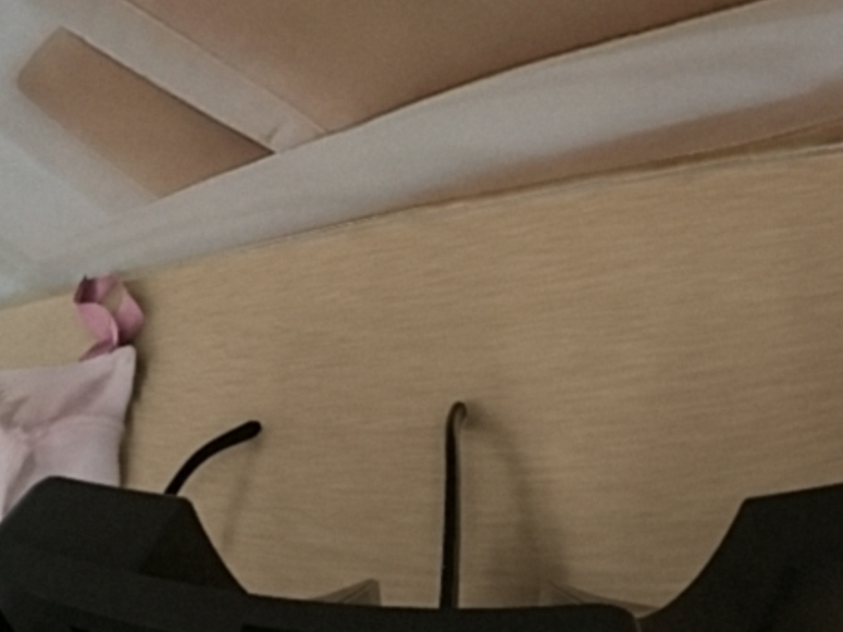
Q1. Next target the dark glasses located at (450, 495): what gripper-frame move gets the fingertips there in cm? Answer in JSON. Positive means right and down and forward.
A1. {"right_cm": -0.3, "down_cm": -1.4, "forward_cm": 2.7}

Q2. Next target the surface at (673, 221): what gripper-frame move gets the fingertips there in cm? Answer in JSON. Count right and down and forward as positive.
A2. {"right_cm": 9.0, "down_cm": -7.6, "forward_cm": 12.0}

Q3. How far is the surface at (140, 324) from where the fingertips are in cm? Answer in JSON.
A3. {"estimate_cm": 30.8}

